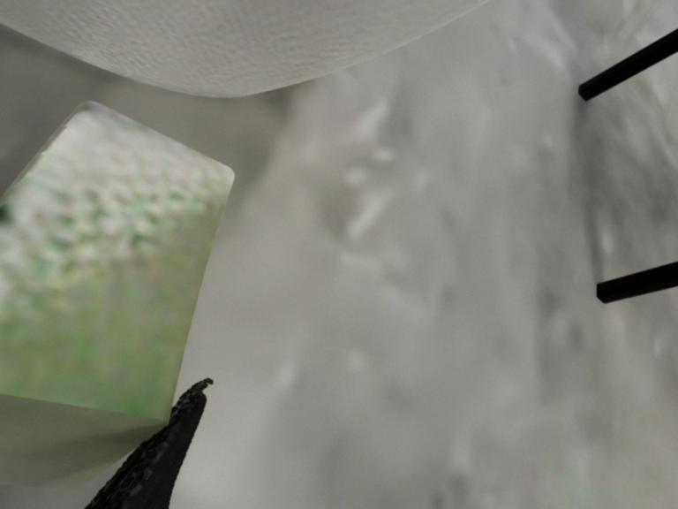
depth from camera for pixel (19, 408)
Answer in centimetres. Roughly is fine. Don't use digits.
twelve centimetres
Find the depth of pixel (48, 262). Answer in centimetres. Roughly is fine. Don't use digits.
thirteen centimetres
Pixel (292, 23) and pixel (64, 459): which one is nearer to the camera?
pixel (64, 459)
How far off is pixel (166, 232) from whoever took this picture (centimetres)? Roughly is fine. Don't use digits.
sixteen centimetres
From the camera, how far is pixel (26, 237) (centimetres)? Roughly is fine. Don't use digits.
thirteen centimetres
For the log: distance between pixel (64, 459) and pixel (292, 23) (centimetres)? Roughly is fine. Don't use digits.
twenty-one centimetres
